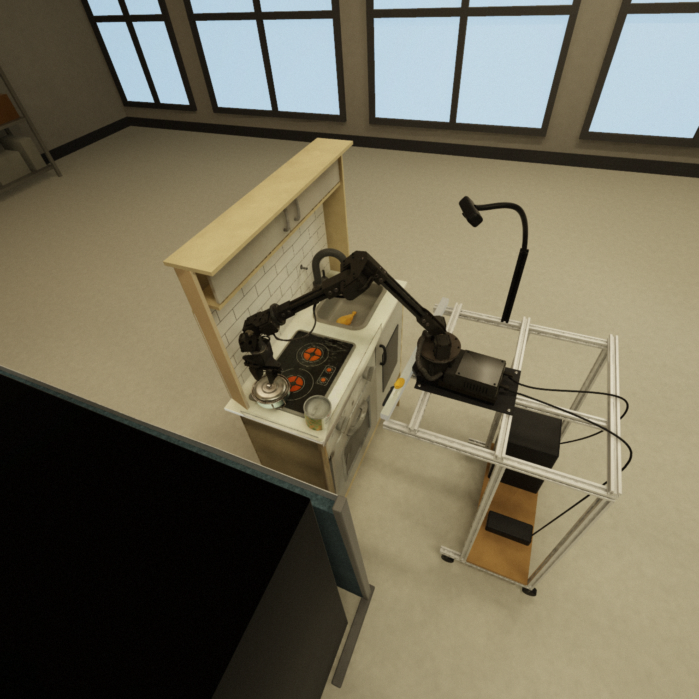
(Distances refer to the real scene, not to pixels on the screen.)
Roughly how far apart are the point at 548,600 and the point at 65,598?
1.329 metres

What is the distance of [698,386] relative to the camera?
1.817m

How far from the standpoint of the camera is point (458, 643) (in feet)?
4.035

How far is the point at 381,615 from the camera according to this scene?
1.292 metres

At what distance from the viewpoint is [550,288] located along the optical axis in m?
2.353

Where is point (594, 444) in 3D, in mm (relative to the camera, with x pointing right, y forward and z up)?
(991, 1654, -385)

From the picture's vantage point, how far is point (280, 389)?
3.370ft

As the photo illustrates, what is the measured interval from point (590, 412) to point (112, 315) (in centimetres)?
258.8

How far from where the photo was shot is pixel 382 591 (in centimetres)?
133.9

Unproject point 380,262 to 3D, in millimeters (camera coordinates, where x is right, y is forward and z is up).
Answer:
(199, 2641, 559)

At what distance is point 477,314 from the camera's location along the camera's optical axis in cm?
119.0

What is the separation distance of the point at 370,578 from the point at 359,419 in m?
0.595

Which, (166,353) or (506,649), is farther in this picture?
(166,353)

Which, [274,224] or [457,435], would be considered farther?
[457,435]

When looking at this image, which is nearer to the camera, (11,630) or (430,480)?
(11,630)

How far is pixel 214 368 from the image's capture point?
208.1cm

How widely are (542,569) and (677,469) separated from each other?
84.9 centimetres

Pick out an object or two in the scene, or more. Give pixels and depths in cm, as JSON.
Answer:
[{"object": "oven door", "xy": [366, 419], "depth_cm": 133.9}, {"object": "tin can", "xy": [314, 412], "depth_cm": 96.4}]
